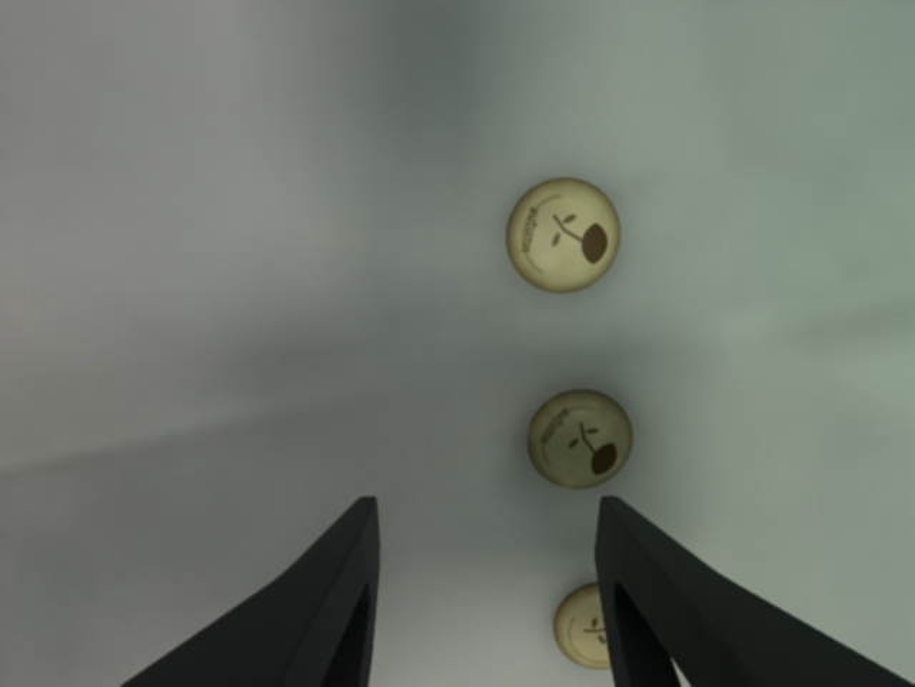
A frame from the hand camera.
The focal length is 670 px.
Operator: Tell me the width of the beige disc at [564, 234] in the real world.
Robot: Roughly 0.025 m
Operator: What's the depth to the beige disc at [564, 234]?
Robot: Roughly 0.144 m
